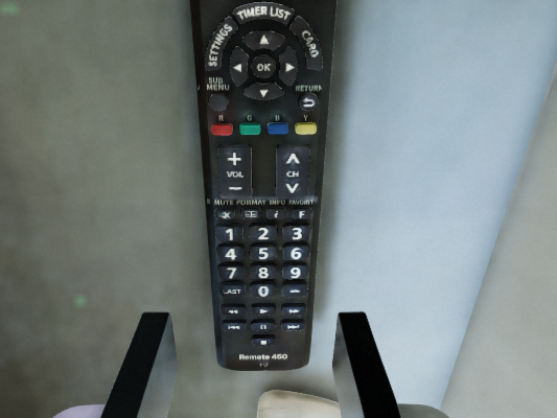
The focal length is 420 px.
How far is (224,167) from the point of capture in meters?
0.165

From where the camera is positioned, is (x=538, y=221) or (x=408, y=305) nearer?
(x=538, y=221)

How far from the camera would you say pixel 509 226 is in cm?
20.7

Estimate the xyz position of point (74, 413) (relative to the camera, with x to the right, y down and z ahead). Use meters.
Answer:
(-0.041, 0.041, 0.082)

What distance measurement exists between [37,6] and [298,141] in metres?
0.113

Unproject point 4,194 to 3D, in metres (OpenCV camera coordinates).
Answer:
(-0.130, -0.007, 0.195)

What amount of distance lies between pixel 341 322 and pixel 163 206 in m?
0.123

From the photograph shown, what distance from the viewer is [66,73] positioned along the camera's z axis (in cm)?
17.0

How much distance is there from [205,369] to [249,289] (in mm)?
90

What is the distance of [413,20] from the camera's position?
0.546 ft

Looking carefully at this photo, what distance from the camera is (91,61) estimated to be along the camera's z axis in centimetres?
16.8

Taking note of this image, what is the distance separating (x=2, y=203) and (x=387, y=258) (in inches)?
7.61

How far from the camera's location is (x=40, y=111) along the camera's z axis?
6.95 inches

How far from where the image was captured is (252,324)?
0.205 m

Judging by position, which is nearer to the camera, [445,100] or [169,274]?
[445,100]

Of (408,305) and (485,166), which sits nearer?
(485,166)

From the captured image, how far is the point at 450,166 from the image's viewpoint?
0.197 metres
